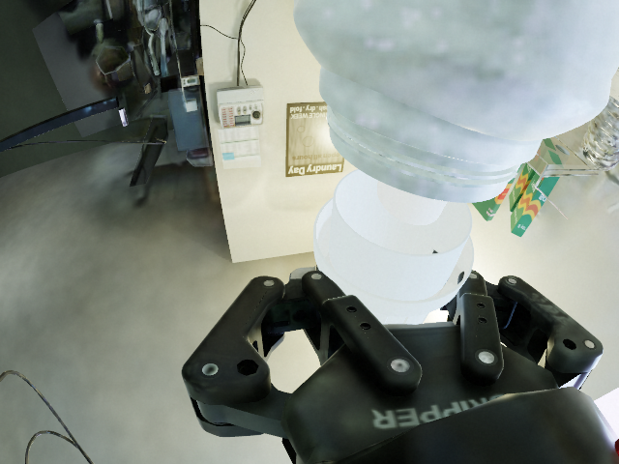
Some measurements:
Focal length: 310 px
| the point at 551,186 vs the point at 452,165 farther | point at 551,186 |
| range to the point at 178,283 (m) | 1.677 |
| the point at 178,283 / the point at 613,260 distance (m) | 1.938 |
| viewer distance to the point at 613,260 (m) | 0.482 |
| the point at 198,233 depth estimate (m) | 1.969 |
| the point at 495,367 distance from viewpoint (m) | 0.065 |
